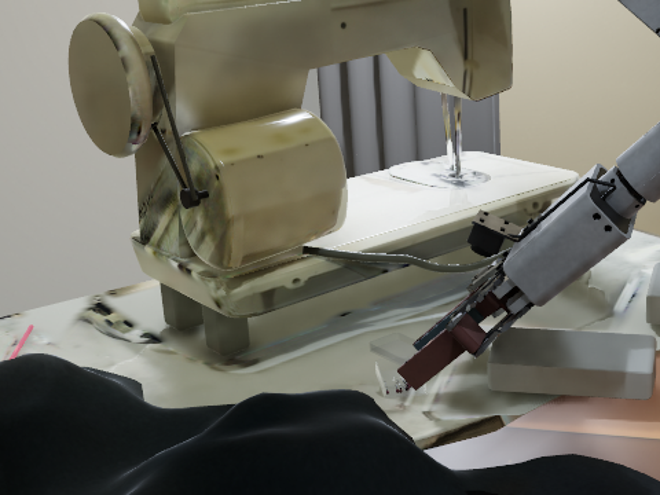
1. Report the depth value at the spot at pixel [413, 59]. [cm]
108.6
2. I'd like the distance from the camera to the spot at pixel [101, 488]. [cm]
79.2
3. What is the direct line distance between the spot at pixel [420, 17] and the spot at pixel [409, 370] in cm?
32.0
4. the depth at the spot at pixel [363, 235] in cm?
100.6
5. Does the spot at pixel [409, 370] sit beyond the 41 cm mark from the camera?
yes
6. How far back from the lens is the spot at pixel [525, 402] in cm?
90.1
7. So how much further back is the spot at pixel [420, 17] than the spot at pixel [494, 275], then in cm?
17.0
